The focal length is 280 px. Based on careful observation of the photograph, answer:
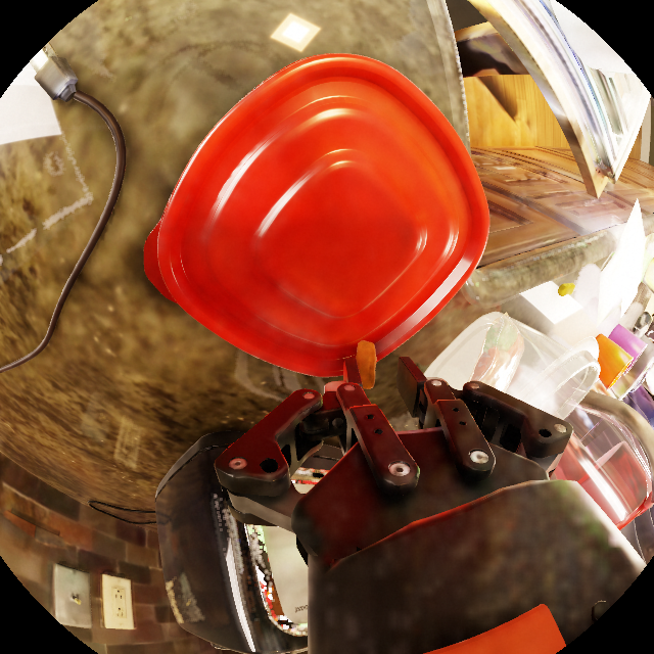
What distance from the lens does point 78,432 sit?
174 millimetres

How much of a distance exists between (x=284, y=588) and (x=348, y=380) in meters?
0.154

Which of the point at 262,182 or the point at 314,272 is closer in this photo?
the point at 262,182

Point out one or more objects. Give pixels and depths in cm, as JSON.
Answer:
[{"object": "red container lid", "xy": [288, 262], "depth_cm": 12.2}, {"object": "black power cable", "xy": [96, 234], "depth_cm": 9.1}, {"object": "white paper sheet", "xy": [621, 273], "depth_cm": 22.7}]

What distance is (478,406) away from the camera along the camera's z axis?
0.113 m

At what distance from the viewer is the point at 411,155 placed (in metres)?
0.104

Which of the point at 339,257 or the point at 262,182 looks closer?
the point at 262,182

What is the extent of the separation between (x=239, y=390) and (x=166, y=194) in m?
0.134

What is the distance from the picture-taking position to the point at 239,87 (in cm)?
7.7

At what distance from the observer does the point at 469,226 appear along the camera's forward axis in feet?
0.451

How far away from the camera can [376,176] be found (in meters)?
0.105

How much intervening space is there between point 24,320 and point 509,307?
1.203 feet

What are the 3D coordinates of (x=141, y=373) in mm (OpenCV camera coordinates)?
(-123, 31, 152)

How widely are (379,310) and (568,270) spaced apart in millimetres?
213

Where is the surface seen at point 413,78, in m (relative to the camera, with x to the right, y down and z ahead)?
(0.039, -0.114, 0.085)

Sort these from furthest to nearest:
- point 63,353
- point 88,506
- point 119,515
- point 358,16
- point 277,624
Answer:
point 119,515
point 88,506
point 63,353
point 277,624
point 358,16

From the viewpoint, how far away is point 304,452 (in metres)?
0.110

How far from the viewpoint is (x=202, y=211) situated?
10.4cm
